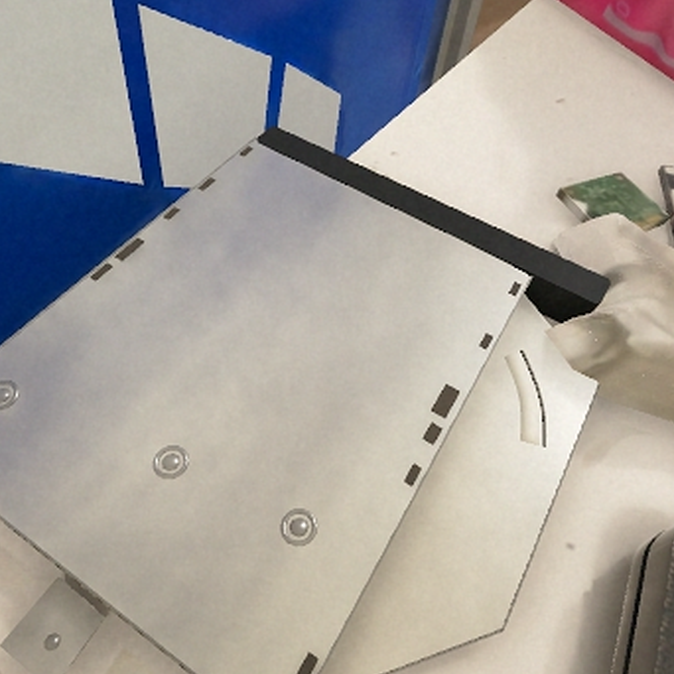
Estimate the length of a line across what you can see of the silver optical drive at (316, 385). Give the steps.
True span ~ 13.1 cm
Endpoints: (125, 622), (458, 210)
Span in the image = sqrt((458 - 125)**2 + (622 - 210)**2) = 530 px
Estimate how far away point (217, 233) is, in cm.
14.7
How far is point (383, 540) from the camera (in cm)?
10.5
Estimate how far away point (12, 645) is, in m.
0.10
